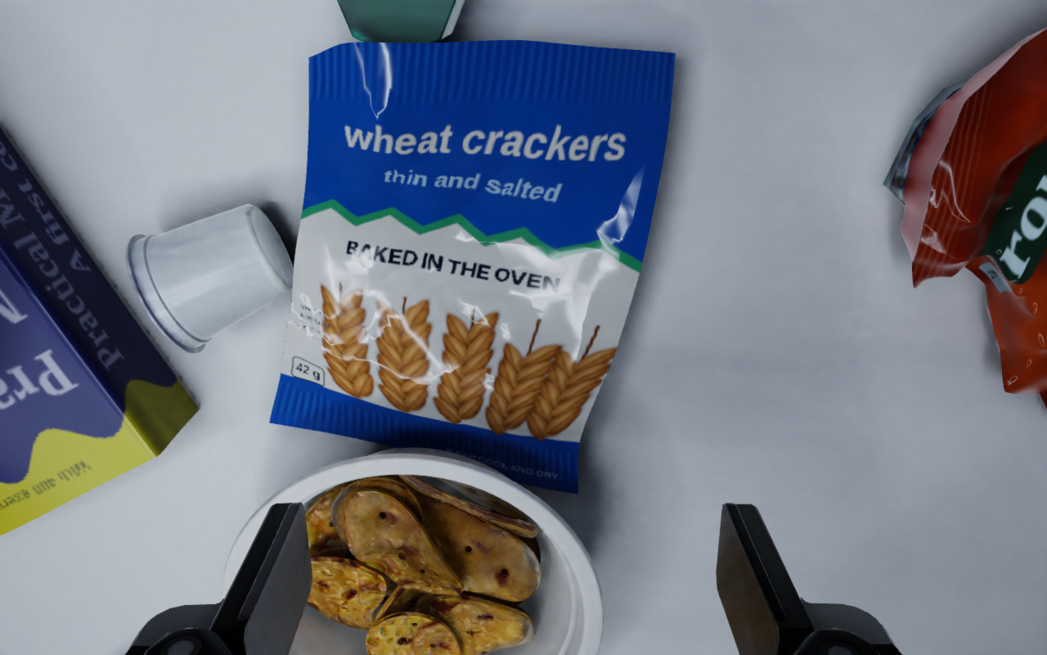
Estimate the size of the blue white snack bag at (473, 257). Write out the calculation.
True size ≈ 12.9 cm
Opposite edges: (296, 238), (639, 275)
Size in the image = √((639 − 296)² + (275 − 238)²) = 345 px
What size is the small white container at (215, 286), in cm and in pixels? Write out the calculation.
True size ≈ 5.9 cm
Opposite edges: (144, 309), (272, 223)
Size in the image = √((272 − 144)² + (309 − 223)²) = 154 px
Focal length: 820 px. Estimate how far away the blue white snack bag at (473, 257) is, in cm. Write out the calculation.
Depth = focal length × true size / size in the image = 820 × 12.9 / 345 = 30.7 cm
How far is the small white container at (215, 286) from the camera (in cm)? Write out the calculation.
Depth = focal length × true size / size in the image = 820 × 5.9 / 154 = 31.4 cm
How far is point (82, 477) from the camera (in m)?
0.33
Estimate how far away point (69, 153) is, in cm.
32.4
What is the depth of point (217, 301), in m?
0.30
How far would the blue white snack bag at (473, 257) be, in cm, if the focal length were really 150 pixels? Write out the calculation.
Depth = focal length × true size / size in the image = 150 × 12.9 / 345 = 5.6 cm
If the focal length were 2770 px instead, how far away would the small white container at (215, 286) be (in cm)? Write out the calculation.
Depth = focal length × true size / size in the image = 2770 × 5.9 / 154 = 106.1 cm
